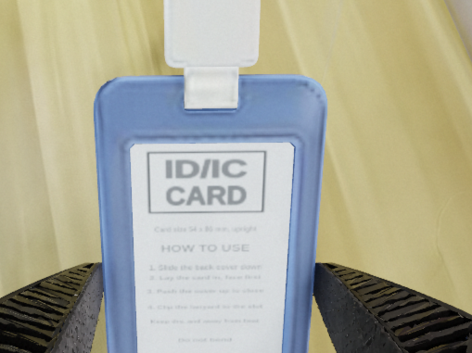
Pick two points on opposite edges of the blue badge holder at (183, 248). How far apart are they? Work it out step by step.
Actual size ≈ 6.8 cm
Edges: (100, 233), (317, 231)
Size in the image = sqrt((317 - 100)^2 + (233 - 231)^2) = 217 px
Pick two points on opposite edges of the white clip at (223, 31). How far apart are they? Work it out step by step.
Actual size ≈ 2.6 cm
Edges: (164, 31), (259, 31)
Size in the image = 259 - 164 = 95 px
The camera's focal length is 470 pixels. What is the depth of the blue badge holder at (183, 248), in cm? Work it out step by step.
Distance from the camera = focal length * actual size / size in the image = 470 * 6.8 / 217 = 14.7 cm
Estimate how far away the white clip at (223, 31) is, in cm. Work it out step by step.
Distance from the camera = focal length * actual size / size in the image = 470 * 2.6 / 95 = 12.9 cm
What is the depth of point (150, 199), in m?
0.15
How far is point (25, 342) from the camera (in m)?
0.11
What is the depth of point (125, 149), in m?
0.14
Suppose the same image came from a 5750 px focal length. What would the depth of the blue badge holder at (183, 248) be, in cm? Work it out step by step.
Distance from the camera = focal length * actual size / size in the image = 5750 * 6.8 / 217 = 180.2 cm
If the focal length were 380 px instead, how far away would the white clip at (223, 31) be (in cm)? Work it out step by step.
Distance from the camera = focal length * actual size / size in the image = 380 * 2.6 / 95 = 10.4 cm
